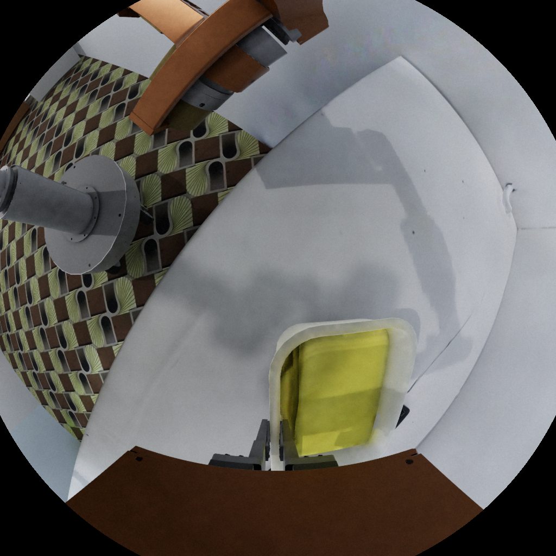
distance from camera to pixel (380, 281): 25.2 centimeters
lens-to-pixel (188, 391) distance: 21.8 centimeters
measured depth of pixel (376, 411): 17.5 centimeters
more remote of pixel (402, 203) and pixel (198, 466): Pixel (402, 203)
